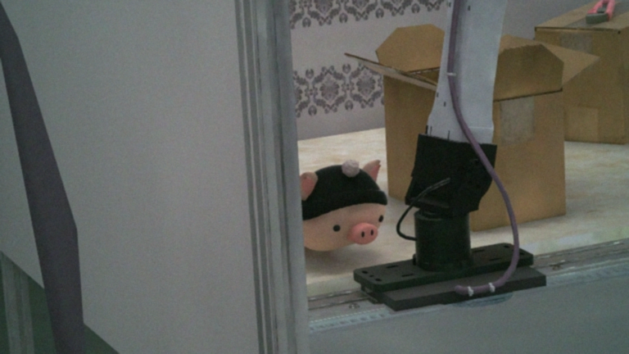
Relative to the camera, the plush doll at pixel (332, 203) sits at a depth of 2.48 m.
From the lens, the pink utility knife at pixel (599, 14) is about 3.05 m away.
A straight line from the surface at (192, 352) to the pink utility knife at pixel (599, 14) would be 1.04 m long.
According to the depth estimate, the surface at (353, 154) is 3.09 m from the camera.
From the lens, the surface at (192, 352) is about 2.26 m away.
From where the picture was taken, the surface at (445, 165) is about 2.38 m away.
